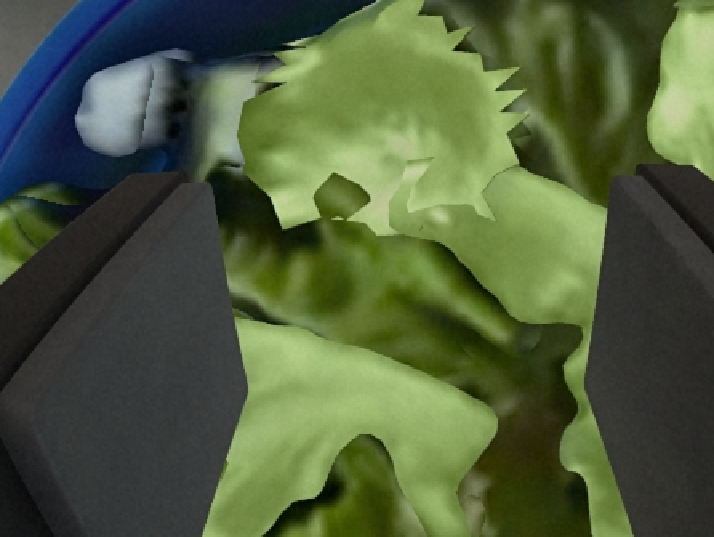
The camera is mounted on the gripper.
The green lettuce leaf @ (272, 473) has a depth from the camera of 10.9 centimeters.
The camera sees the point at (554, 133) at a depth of 10.9 centimeters.
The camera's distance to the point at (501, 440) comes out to 11.2 centimeters.
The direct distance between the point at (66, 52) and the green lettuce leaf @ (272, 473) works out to 9.1 centimeters.
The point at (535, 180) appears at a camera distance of 10.3 centimeters.
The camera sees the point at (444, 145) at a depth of 10.5 centimeters.
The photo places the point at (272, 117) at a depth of 10.9 centimeters.
